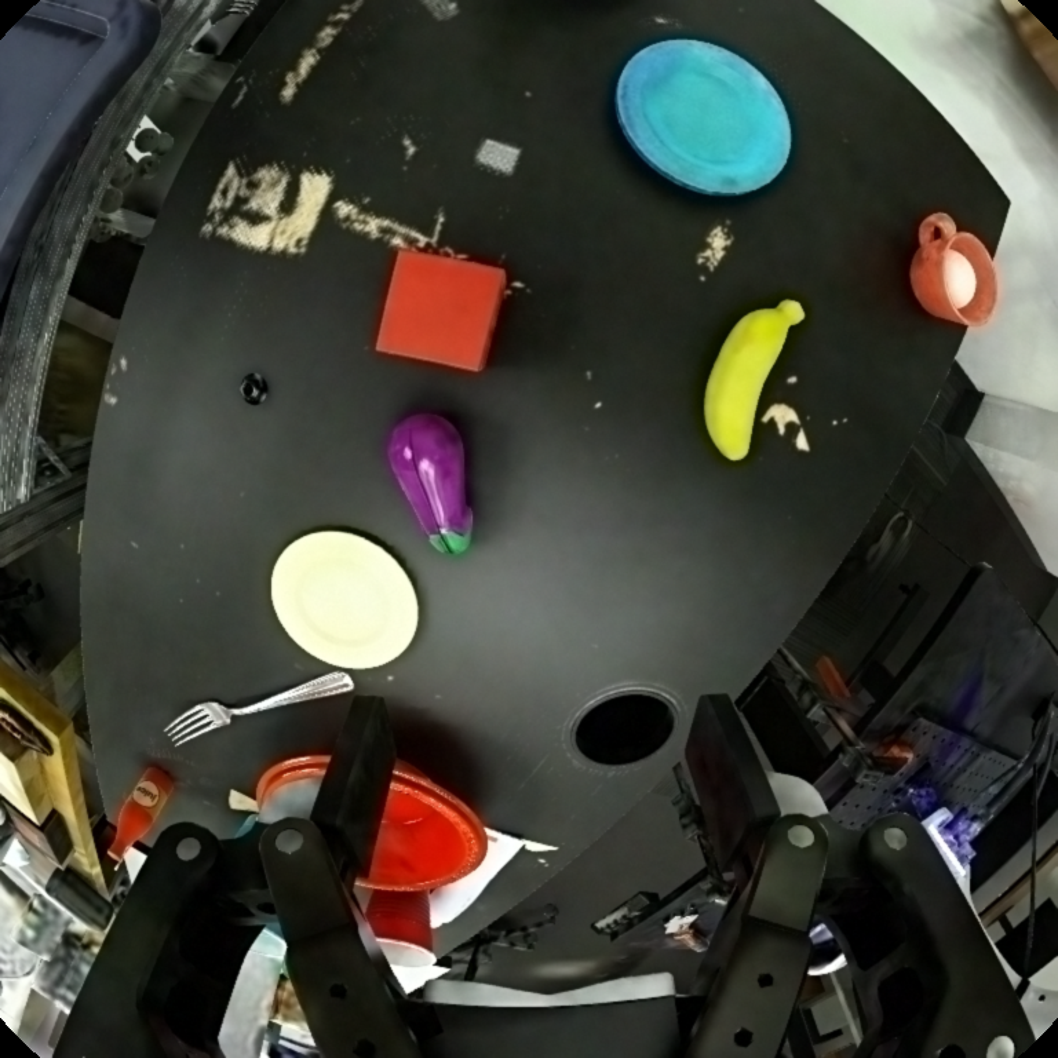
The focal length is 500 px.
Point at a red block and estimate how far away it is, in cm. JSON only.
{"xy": [467, 303], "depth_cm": 19.2}
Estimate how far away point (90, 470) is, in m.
0.250
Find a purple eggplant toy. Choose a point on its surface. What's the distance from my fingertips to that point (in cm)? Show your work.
Where the fingertips would meet: pixel (541, 707), depth ≈ 11.9 cm
Purple eggplant toy: pixel (444, 515), depth ≈ 24.1 cm
Forward = object depth − fingertip depth = 24.1 − 11.9 = 12.2 cm
Right of the fingertips ≈ -4.5 cm
Down from the fingertips ≈ -5.1 cm
Distance = √(forward² + right² + down²) = √(12.2² + (-4.5)² + (-5.1)²) = 14.0 cm
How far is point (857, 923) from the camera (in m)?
0.061
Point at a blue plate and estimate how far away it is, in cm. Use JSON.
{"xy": [729, 143], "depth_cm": 19.2}
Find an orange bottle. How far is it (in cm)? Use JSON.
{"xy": [138, 813], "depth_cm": 30.3}
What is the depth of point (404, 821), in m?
0.370
